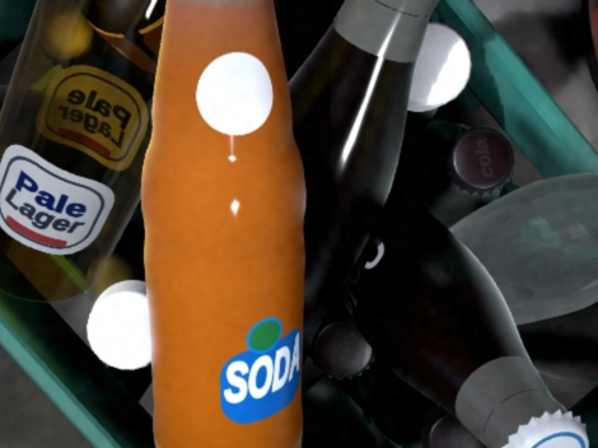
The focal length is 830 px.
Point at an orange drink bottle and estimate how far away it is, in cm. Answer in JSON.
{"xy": [223, 52], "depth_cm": 22.2}
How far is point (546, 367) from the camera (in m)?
0.386
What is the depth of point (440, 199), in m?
0.383
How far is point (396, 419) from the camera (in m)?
0.404
